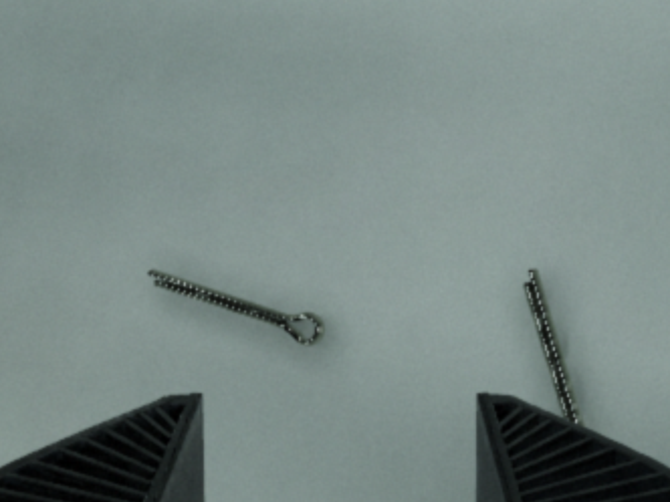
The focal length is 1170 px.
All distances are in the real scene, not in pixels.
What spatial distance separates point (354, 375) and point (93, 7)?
12.7cm

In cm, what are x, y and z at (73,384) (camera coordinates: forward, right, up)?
(32.7, -7.2, -3.7)

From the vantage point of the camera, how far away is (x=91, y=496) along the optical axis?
5.33 inches

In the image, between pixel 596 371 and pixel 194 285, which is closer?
pixel 596 371

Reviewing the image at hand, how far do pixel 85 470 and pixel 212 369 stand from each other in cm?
16.3

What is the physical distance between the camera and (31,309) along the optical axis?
0.33 m

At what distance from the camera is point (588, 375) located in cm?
26.7

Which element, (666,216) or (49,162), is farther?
(49,162)

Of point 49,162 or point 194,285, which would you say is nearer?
point 194,285

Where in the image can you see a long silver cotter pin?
[533,291]

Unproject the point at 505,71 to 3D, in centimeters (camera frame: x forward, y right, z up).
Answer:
(27.7, 4.0, 4.3)

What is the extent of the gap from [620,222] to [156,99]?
0.13 m

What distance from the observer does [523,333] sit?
0.27m

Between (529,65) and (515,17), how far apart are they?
12mm

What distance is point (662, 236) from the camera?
0.857 feet

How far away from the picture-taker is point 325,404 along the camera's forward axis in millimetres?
295

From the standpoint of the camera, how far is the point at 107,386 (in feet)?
1.06

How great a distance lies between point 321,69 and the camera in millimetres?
297
